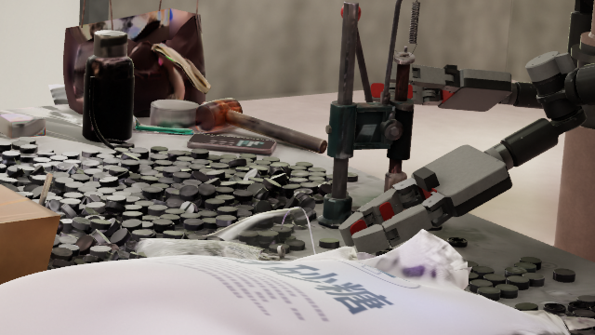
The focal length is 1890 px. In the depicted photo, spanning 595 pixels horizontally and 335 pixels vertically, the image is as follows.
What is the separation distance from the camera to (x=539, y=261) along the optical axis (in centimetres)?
302.7

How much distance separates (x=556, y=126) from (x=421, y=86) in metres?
0.741

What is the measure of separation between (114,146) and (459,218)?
0.717 m

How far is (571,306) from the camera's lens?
111.21 inches

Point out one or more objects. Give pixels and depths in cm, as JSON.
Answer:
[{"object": "black disc", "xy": [569, 274], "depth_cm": 296.8}, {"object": "green hand press", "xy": [387, 120], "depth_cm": 317.6}, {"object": "grey cylinder", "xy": [161, 108], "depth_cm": 377.8}, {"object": "black bottle", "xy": [104, 119], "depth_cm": 365.3}, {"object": "dark smartphone", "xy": [229, 147], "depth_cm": 365.5}, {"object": "thin green rod", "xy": [183, 129], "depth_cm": 376.5}]

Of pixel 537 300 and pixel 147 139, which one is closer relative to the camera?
pixel 537 300

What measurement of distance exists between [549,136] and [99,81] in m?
0.989

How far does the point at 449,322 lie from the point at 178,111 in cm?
146.0

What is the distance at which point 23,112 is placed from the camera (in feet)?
12.749

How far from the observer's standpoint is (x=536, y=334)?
2.497 m

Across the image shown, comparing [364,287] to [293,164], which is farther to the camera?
[293,164]

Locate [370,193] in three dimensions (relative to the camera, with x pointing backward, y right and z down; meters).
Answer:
(-3.428, 0.132, 0.046)

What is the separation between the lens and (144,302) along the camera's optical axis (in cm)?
214.6

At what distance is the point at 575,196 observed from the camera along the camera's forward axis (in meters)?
3.426

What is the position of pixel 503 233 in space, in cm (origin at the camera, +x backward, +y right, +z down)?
(-322.5, 35.1, 11.2)

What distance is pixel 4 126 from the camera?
12.061ft

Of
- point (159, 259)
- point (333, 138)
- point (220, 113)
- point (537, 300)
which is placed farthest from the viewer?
point (220, 113)

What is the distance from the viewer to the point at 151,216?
3.165 m
